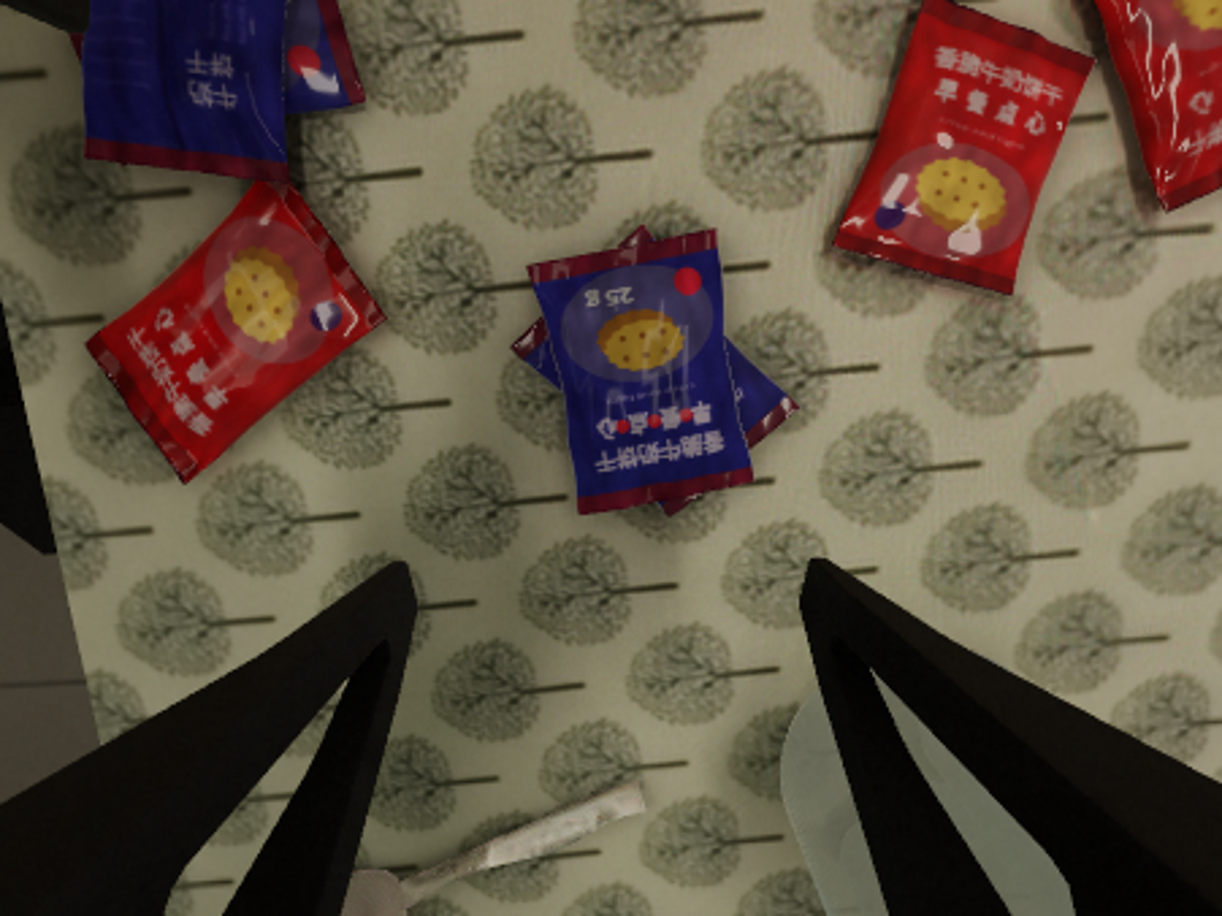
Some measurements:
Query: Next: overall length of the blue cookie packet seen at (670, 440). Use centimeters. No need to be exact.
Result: The longest visible dimension of the blue cookie packet seen at (670, 440) is 10 cm.
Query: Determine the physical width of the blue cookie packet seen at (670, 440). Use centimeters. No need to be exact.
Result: From the image, the width of the blue cookie packet seen at (670, 440) is estimated at 6 cm.
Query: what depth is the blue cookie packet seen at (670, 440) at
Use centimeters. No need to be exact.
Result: The blue cookie packet seen at (670, 440) is at a depth of 19 cm.
